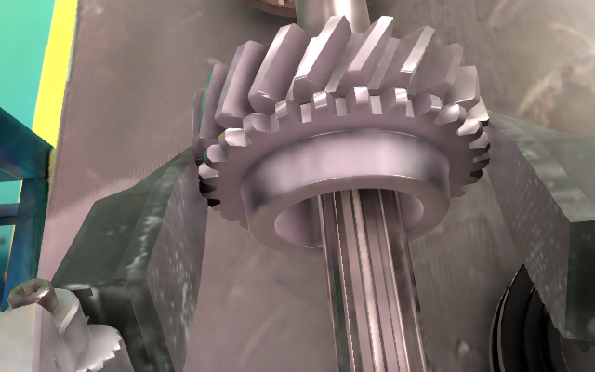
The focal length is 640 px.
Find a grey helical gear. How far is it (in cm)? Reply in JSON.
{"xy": [433, 145], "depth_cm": 11.7}
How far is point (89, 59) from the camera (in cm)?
22.2
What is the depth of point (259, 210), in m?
0.12
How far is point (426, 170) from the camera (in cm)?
11.3
